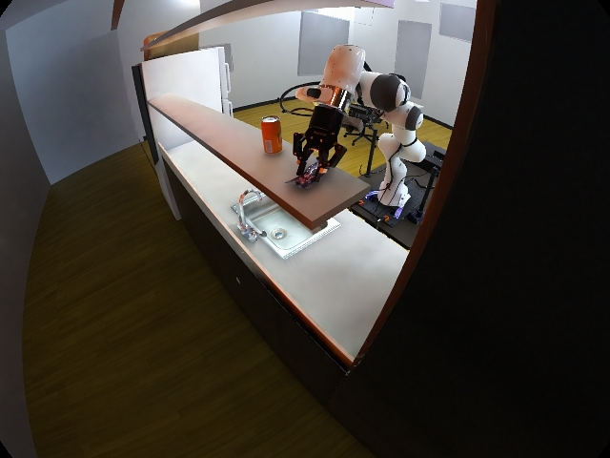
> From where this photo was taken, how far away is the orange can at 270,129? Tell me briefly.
Approximately 26.0 inches.
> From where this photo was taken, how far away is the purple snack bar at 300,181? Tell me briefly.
Approximately 23.1 inches.
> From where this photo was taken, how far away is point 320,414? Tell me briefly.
Approximately 50.6 inches.
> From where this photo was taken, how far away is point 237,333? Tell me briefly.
Approximately 66.5 inches.
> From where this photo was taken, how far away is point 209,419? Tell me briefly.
Approximately 47.7 inches.
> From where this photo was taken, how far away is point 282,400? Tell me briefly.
Approximately 53.2 inches.
